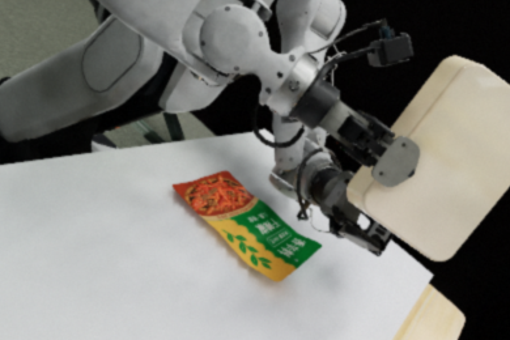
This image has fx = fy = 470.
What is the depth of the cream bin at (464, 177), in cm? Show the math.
Physical span: about 20.9 cm
Edge pixels: (393, 232), (507, 83)
Span in the image = sqrt((507 - 393)^2 + (232 - 83)^2) = 188 px
Depth = focal length * physical span / span in the image = 470 * 20.9 / 188 = 52.2 cm
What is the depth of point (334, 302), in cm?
73.0
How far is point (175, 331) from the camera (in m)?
0.53
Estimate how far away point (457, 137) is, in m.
0.53
